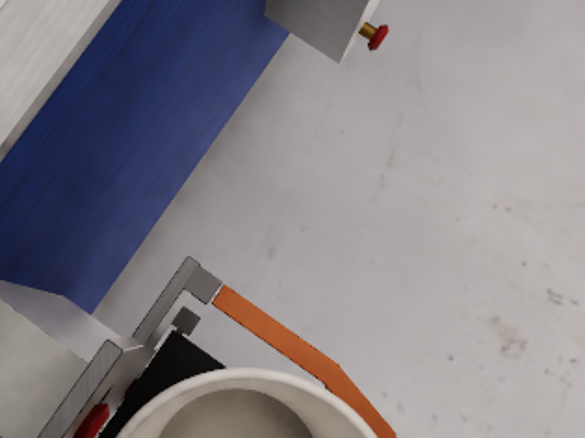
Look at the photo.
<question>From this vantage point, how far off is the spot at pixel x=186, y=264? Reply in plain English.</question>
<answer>The depth is 0.230 meters.</answer>
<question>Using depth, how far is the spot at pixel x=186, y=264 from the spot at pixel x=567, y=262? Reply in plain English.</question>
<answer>I'd say 0.282 meters.</answer>
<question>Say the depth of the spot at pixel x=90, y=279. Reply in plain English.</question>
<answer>Around 0.353 meters.</answer>
